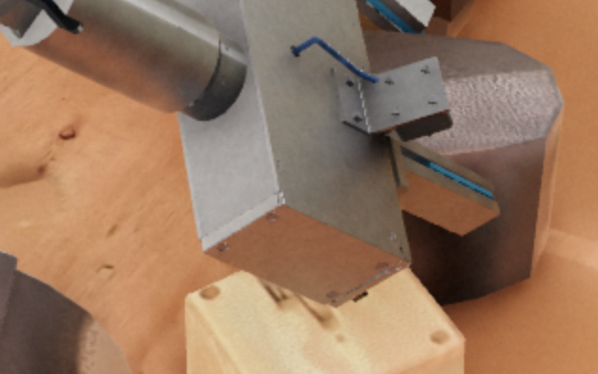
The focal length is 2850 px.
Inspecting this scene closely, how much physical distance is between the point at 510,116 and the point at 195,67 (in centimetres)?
24.2

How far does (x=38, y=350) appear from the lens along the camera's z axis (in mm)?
1216

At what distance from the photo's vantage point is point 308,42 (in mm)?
1175

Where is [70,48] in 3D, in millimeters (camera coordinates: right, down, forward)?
(-87, -53, 1090)

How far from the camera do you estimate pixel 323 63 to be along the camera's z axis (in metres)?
1.194

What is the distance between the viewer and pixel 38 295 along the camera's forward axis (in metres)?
1.235

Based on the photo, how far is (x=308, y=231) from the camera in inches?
44.73

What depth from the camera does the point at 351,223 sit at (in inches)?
45.26

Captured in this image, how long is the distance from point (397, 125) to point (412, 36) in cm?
17.6

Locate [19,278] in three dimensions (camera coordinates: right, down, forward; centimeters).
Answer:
(-12.1, 4.0, 123.6)

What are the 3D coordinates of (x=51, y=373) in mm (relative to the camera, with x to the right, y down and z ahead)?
(-105, 79, 1214)

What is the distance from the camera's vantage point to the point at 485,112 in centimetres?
132.3

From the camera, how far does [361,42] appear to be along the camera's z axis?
1228 millimetres

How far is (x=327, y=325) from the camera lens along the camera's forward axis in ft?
4.032
